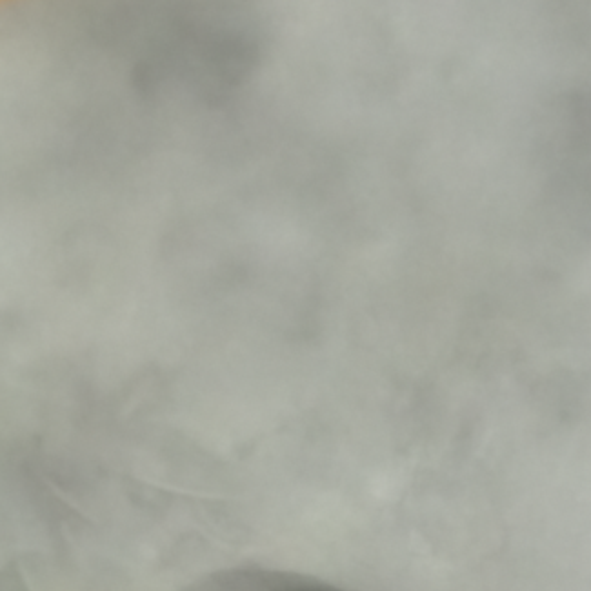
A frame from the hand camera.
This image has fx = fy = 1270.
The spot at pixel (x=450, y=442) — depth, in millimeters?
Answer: approx. 442 millimeters
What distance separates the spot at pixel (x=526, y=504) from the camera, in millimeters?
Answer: approx. 439 millimeters
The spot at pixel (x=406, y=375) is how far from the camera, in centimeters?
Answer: approx. 44.4 centimeters
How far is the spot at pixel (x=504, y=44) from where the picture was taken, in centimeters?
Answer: approx. 43.9 centimeters
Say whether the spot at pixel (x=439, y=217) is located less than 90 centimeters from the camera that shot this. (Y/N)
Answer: Y
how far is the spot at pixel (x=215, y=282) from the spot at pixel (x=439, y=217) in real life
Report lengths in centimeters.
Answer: approx. 8.2 centimeters
